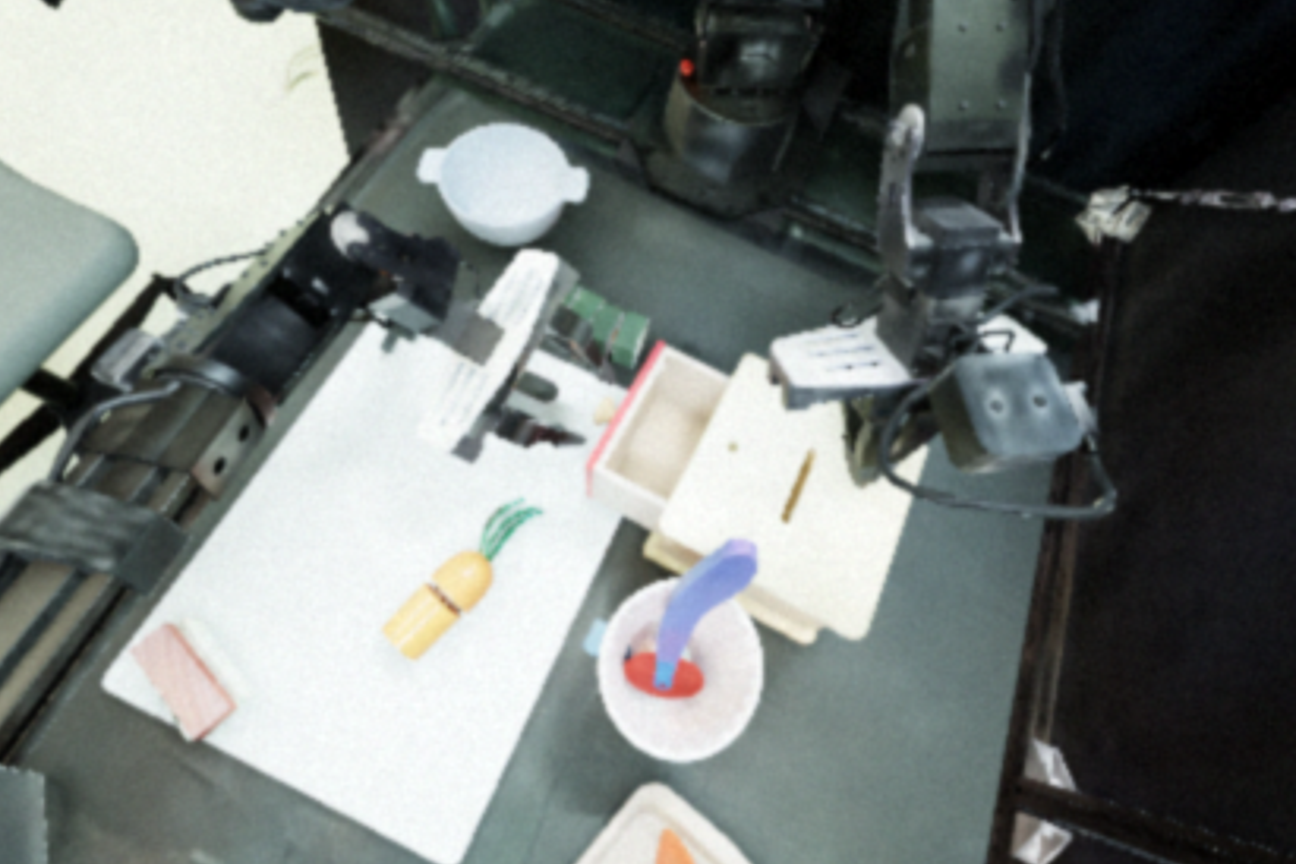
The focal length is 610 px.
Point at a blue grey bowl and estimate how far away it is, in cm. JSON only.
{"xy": [512, 181], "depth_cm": 62.8}
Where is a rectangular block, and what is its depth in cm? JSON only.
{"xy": [171, 651], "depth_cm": 40.1}
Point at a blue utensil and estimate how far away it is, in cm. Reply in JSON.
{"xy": [670, 673], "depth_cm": 42.1}
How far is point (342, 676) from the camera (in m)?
0.44
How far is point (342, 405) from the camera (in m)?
0.51
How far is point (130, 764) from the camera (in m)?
0.41
